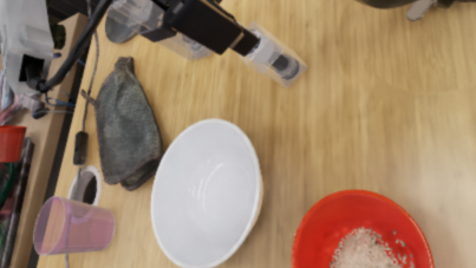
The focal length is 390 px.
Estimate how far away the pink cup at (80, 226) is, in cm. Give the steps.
Actual span ≈ 10.6 cm
Edge pixels: (35, 226), (115, 226)
Span in the image = 115 − 35 = 80 px
Distance from the camera = focal length × actual span ÷ span in the image = 390 × 10.6 ÷ 80 = 51.7 cm
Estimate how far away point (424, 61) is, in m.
0.366
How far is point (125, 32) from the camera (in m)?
0.713
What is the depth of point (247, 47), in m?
0.353
